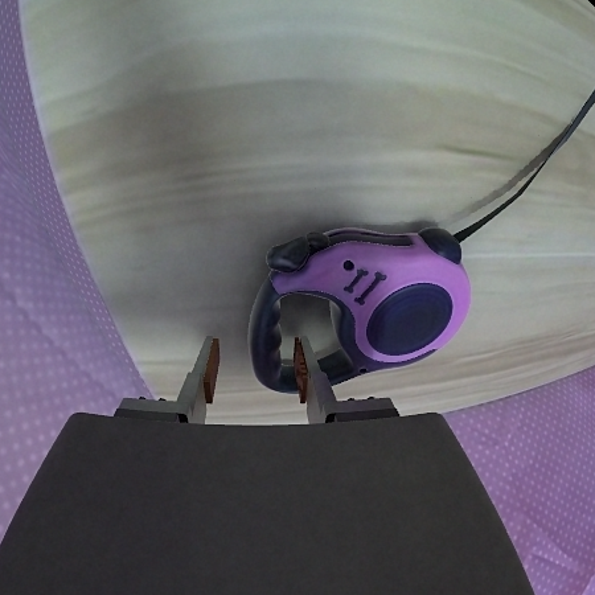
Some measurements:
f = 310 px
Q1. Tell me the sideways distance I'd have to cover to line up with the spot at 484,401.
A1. Right by 24.3 centimeters

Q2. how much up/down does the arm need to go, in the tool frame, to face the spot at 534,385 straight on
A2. Down by 9.6 centimeters

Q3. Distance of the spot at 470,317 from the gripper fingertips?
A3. About 15.0 centimeters

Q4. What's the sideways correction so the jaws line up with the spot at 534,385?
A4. Right by 32.5 centimeters

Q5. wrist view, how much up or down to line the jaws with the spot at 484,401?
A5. Down by 10.7 centimeters

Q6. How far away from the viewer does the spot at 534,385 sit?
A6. About 24.9 centimeters

